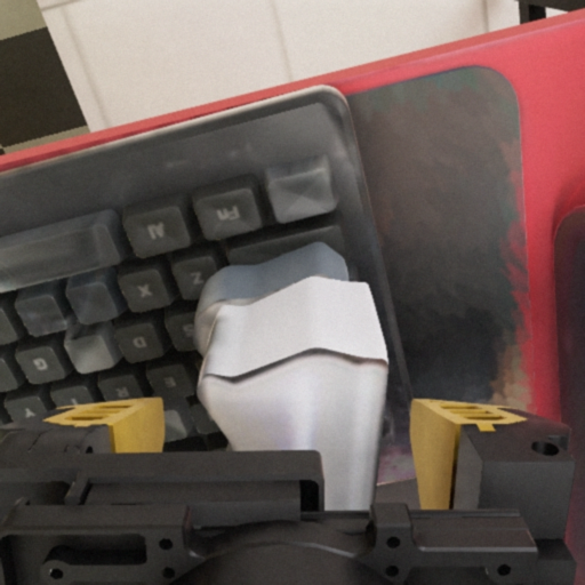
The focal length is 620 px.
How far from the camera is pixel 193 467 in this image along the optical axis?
0.122 metres

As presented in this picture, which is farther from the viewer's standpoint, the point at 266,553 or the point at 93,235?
the point at 93,235

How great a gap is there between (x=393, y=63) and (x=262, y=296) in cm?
9.3

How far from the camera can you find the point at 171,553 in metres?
0.110

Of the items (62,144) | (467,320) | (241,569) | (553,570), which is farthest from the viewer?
(467,320)

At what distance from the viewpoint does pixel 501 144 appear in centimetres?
21.5

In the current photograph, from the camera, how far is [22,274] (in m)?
0.210

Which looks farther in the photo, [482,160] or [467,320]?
[467,320]

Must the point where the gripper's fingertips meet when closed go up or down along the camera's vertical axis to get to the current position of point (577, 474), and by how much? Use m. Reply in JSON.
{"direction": "down", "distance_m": 0.036}

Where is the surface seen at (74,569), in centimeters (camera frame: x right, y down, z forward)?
(-3.9, 4.9, 11.1)

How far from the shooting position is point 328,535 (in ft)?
0.370

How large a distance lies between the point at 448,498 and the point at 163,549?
77mm

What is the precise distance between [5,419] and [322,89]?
0.172 m

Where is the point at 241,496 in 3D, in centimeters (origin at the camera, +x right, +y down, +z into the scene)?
(-0.9, 3.8, 11.5)

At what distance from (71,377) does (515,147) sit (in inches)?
7.20

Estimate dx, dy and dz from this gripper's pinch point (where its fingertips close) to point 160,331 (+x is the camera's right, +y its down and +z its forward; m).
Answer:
(-0.046, -0.029, 0.011)

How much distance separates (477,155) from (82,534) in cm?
17.4

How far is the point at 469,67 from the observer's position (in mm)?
204

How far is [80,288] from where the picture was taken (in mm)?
211

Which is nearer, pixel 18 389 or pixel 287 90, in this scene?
pixel 287 90

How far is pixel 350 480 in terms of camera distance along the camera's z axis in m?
0.162

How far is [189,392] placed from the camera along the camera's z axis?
9.13 inches

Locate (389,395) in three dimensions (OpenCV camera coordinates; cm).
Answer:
(3.8, 4.0, 24.2)

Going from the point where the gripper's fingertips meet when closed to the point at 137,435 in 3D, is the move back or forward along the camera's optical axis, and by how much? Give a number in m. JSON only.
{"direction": "back", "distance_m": 0.040}

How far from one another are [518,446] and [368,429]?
0.117 ft

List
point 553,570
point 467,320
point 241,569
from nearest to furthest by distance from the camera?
point 241,569 → point 553,570 → point 467,320

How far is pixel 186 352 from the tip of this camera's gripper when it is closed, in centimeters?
4.7
